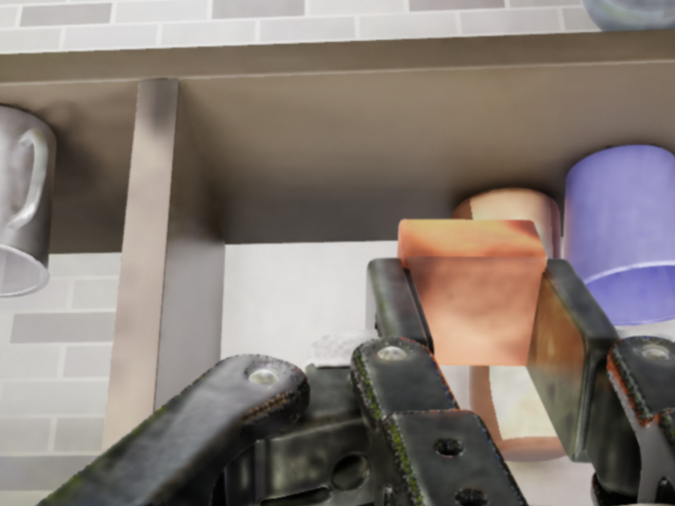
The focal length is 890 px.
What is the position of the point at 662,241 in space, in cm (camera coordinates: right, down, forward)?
(9.5, -0.4, 26.8)

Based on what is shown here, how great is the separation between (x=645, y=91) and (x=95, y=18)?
0.837ft

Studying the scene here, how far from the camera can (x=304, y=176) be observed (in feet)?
1.00

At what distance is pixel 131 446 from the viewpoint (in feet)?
0.34

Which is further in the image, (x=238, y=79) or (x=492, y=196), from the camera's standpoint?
(x=492, y=196)

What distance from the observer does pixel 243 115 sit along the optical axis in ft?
0.89

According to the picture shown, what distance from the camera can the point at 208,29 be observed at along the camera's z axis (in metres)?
0.41

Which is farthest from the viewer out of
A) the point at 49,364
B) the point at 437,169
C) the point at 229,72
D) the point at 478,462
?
the point at 49,364

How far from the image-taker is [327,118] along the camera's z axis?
275 millimetres

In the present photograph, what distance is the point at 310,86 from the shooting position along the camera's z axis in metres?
0.26

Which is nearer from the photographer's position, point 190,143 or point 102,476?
point 102,476

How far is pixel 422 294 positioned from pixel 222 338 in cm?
17.8

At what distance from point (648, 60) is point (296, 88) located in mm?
99

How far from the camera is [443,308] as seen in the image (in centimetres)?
16.7

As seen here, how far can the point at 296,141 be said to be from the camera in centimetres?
28.5

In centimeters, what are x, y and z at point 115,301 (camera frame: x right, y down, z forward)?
(-8.7, 1.9, 34.6)

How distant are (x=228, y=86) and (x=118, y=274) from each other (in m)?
0.12
